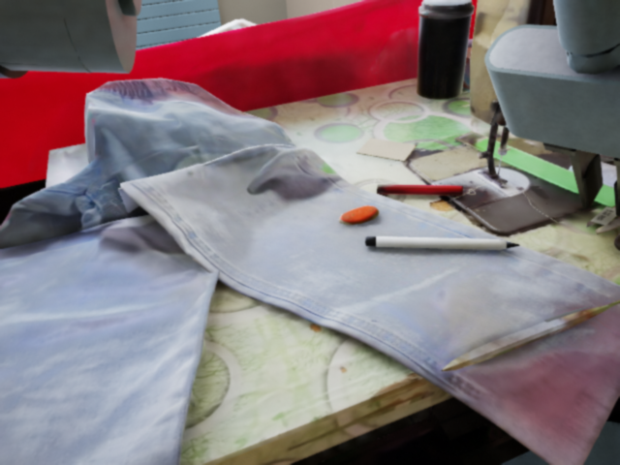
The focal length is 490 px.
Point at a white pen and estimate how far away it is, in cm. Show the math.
Location: (369, 242)
Edges: (365, 241), (520, 245)
Size in the image = sqrt((520 - 365)^2 + (245 - 241)^2) = 155 px
True size ≈ 13.6 cm
Depth = focal length * true size / size in the image = 490 * 13.6 / 155 = 43.0 cm
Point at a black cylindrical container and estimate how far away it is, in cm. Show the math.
Location: (446, 39)
Edges: (442, 99), (445, 19)
Size in the image = sqrt((445 - 442)^2 + (99 - 19)^2) = 80 px
True size ≈ 11.6 cm
Depth = focal length * true size / size in the image = 490 * 11.6 / 80 = 71.0 cm
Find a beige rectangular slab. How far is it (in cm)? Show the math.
Location: (387, 151)
Edges: (363, 145), (410, 153)
Size in the image = sqrt((410 - 363)^2 + (153 - 145)^2) = 48 px
True size ≈ 6.4 cm
Depth = focal length * true size / size in the image = 490 * 6.4 / 48 = 65.3 cm
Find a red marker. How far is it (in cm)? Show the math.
Location: (453, 189)
Edges: (377, 189), (462, 190)
Size in the image = sqrt((462 - 377)^2 + (190 - 189)^2) = 85 px
True size ≈ 9.1 cm
Depth = focal length * true size / size in the image = 490 * 9.1 / 85 = 52.5 cm
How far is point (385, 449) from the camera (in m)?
1.033
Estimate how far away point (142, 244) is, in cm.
48.4
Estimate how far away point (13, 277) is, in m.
0.457
